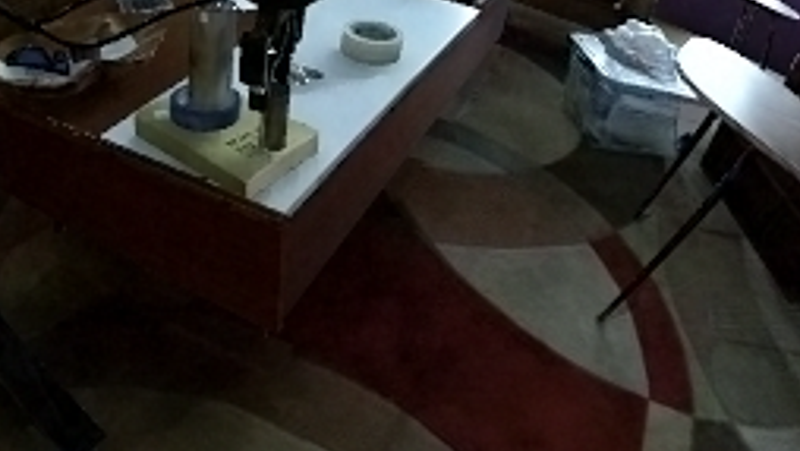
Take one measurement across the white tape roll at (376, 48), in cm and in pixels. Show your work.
Actual span: about 10.5 cm
Opposite edges: (340, 42), (403, 42)
Span in pixels = 403 - 340 = 63 px
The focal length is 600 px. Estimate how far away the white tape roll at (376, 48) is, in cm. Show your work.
Depth = focal length * actual span / span in pixels = 600 * 10.5 / 63 = 100.0 cm
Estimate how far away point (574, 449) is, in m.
0.955
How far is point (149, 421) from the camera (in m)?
0.884
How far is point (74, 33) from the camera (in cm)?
88.4
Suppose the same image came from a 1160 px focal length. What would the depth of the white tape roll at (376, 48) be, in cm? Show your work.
Depth = focal length * actual span / span in pixels = 1160 * 10.5 / 63 = 193.3 cm
